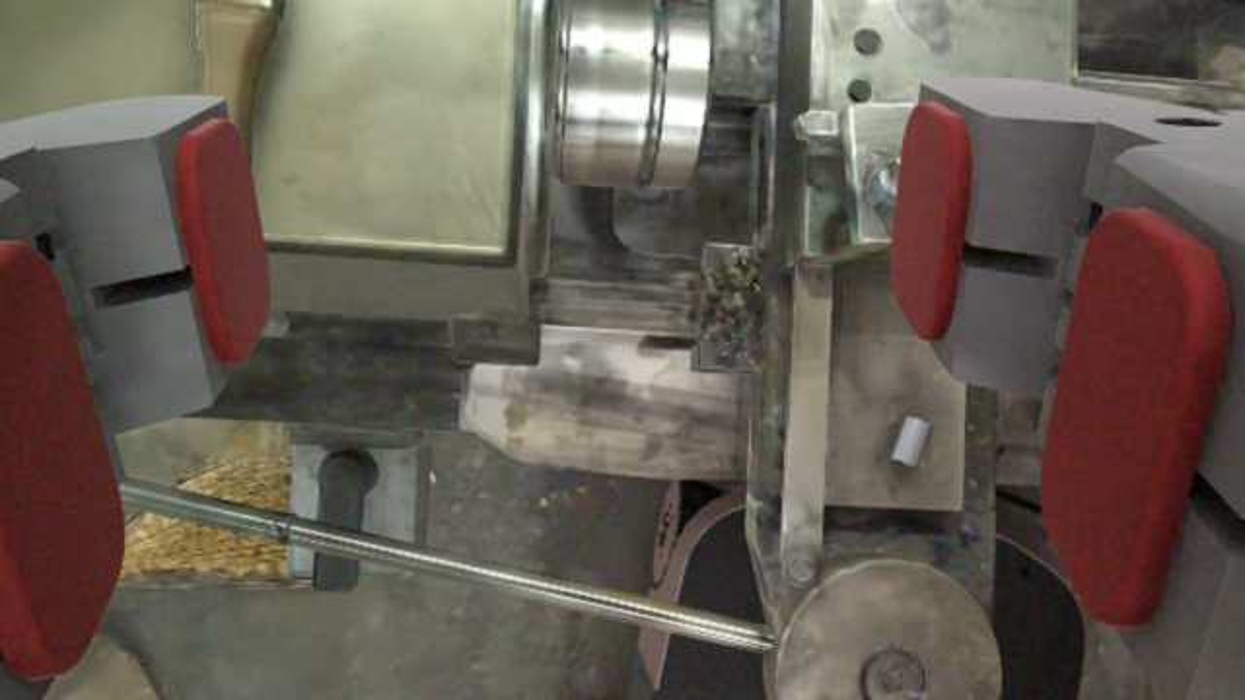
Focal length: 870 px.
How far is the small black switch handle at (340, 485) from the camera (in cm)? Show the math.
Actual size ~ 3.2 cm
Opposite edges: (317, 480), (369, 492)
Size in pixels = sqrt((369 - 317)**2 + (492 - 480)**2) = 53 px
Depth = focal length * actual size / size in pixels = 870 * 3.2 / 53 = 52.5 cm
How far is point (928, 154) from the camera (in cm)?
11.9
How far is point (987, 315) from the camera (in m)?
0.110
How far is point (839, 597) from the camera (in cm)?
37.4
